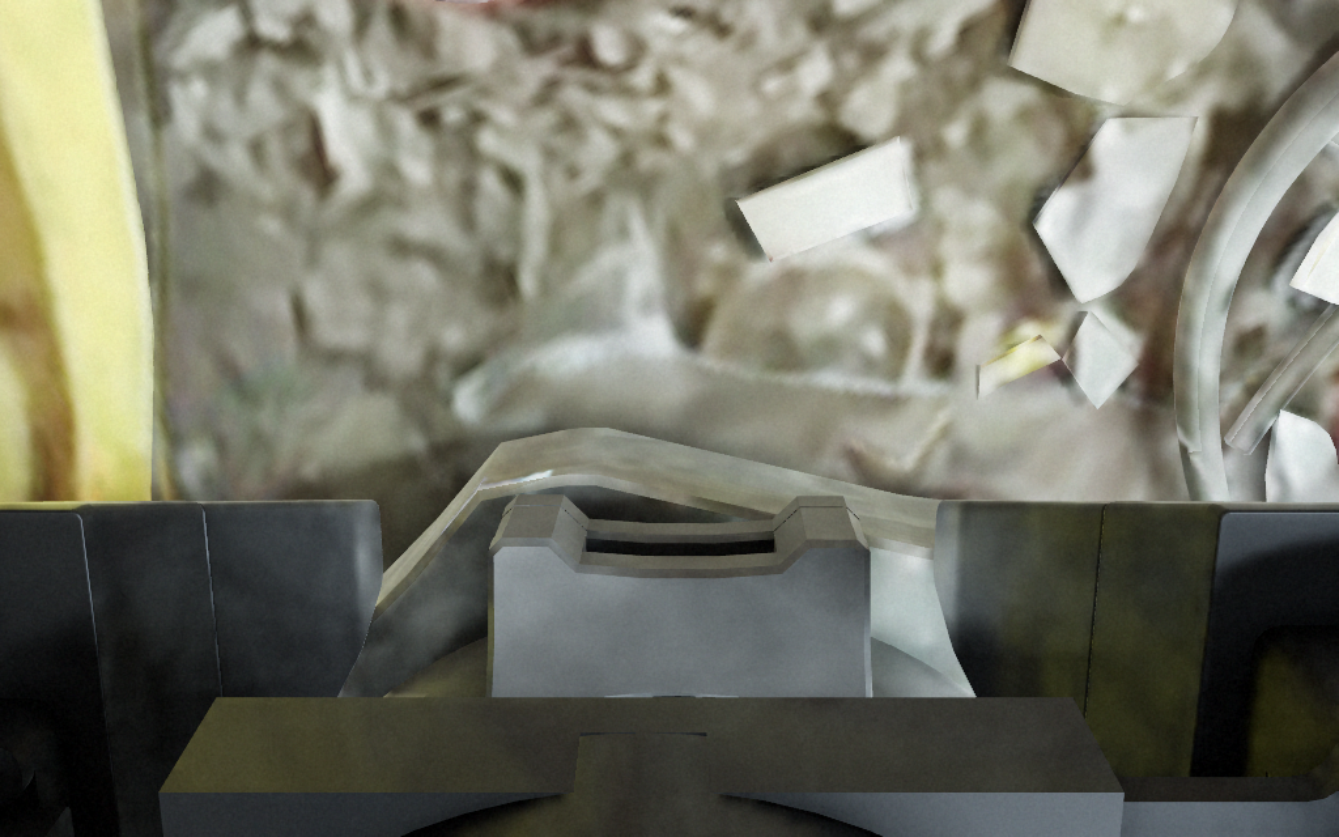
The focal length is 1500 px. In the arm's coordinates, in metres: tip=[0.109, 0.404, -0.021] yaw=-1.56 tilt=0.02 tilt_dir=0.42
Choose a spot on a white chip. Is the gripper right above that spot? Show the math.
White chip: at (836, 192)
Going straight down, the gripper lands at: (659, 506)
Gap right in the picture ~ 0.025 m
Gap up in the picture ~ 0.034 m
Picture right, in the arm's axes = (cos(yaw), sin(yaw)) = (cos(-1.56), sin(-1.56)) = (0.011, -1.000)
Picture up, in the arm's axes = (-sin(yaw), cos(yaw)) = (1.000, 0.011)
Move = gap right * picture right + gap up * picture up = 0.025 * (0.011, -1.000) + 0.034 * (1.000, 0.011) = (0.034, -0.025) m
New position = tip + move = (0.109, 0.404) + (0.034, -0.025) = (0.143, 0.379) m
Length of the move = sqrt(0.034**2 + (-0.025)**2) = 0.042 m
Lined up (within 0.02 m)? 0.042 >= 0.02, so no
